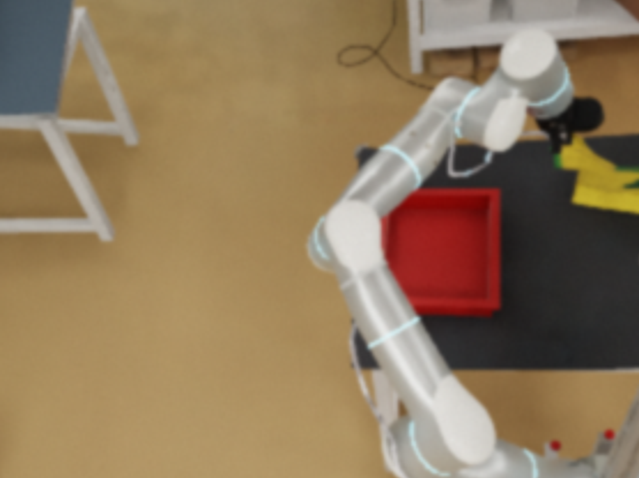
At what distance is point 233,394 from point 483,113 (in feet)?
4.851

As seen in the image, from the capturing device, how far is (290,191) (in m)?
3.248

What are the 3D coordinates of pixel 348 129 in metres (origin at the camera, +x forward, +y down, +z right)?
(3.411, -0.437, 0.111)

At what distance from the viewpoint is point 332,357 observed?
9.116 feet

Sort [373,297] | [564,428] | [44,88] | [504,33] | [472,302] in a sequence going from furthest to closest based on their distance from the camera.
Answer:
1. [504,33]
2. [44,88]
3. [564,428]
4. [472,302]
5. [373,297]

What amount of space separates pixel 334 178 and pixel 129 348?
1.029 meters

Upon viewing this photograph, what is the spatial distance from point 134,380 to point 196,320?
0.308m

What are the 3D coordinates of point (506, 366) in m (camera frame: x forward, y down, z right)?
(1.862, 0.284, 0.412)

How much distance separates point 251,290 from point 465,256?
43.98 inches

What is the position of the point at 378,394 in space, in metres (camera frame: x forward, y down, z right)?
(2.091, 0.392, 0.147)

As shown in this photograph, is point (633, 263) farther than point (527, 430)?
No

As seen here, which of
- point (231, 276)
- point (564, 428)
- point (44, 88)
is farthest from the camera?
point (231, 276)

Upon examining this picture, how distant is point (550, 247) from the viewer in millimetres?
2043

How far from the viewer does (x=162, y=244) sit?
316.6 cm

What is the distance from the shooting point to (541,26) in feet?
11.084

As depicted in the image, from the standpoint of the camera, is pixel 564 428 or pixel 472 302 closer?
pixel 472 302

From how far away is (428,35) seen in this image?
3433 millimetres

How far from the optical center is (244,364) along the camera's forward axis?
2.800 meters

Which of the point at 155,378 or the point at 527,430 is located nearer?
the point at 527,430

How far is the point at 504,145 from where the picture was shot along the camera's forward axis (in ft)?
5.342

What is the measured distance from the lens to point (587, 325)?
1903 millimetres

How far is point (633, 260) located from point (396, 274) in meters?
0.538

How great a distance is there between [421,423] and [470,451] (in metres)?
0.090
